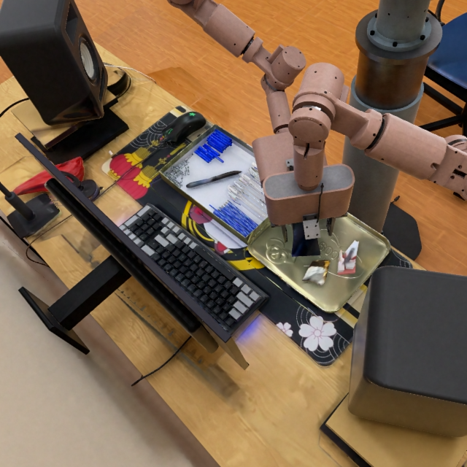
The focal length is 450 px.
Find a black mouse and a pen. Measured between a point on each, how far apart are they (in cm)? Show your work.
Black mouse: at (184, 126), depth: about 121.7 cm
Pen: at (233, 173), depth: about 114.2 cm
Gap in the image plane: about 19.0 cm
Depth gap = 121.7 - 114.2 = 7.5 cm
Straight-line distance = sqrt(gap in the image plane^2 + depth gap^2) = sqrt(19.0^2 + 7.5^2) = 20.4 cm
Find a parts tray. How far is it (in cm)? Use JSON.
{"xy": [233, 157], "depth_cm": 118.3}
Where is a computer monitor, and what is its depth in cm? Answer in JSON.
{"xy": [182, 311], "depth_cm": 66.5}
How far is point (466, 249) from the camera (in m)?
1.758
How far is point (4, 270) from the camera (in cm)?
78.0
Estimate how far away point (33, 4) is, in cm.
98.3
